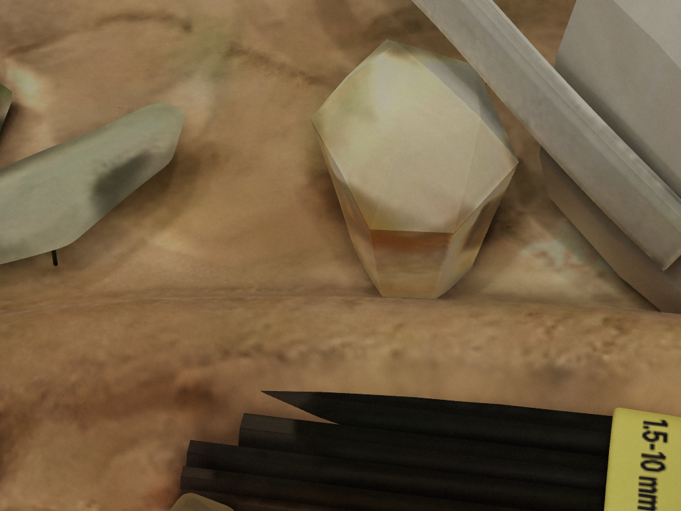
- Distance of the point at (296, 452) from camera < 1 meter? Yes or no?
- yes
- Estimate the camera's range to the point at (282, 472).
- 0.438 meters
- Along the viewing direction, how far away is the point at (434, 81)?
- 0.473 meters
